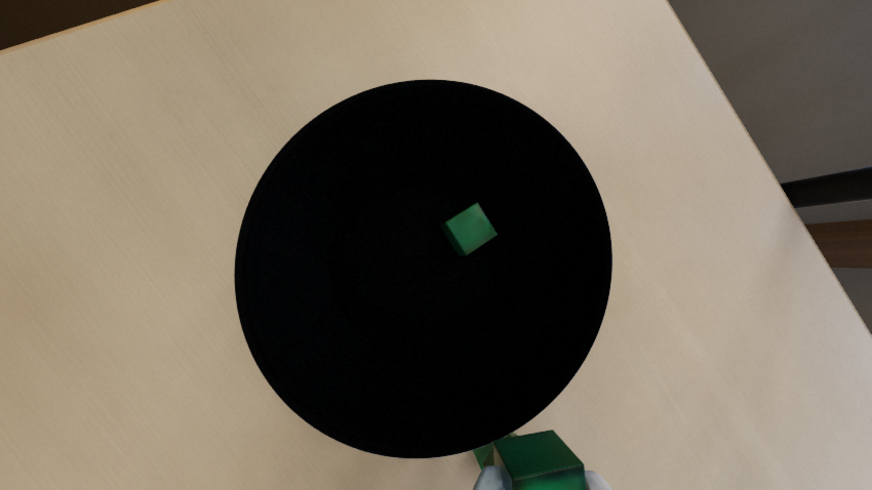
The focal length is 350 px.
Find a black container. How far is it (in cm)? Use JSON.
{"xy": [366, 323], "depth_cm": 17.8}
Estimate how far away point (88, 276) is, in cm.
15.7
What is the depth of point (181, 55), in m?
0.177
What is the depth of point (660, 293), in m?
0.236
